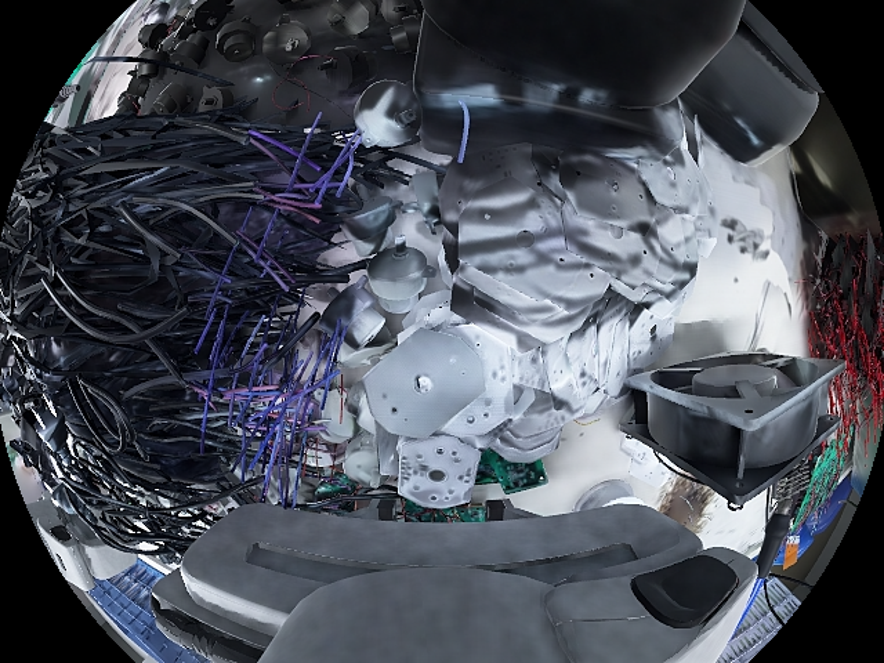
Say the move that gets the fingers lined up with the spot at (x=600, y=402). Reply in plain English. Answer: Slide 4.2 inches right and 2.5 inches up.
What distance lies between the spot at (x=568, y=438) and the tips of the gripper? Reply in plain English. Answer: The spot at (x=568, y=438) is 3.9 inches away.
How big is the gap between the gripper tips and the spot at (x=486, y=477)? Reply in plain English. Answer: Approximately 1.6 inches.
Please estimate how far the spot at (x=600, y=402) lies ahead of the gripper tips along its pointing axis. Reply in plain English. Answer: Close to 0.3 inches.
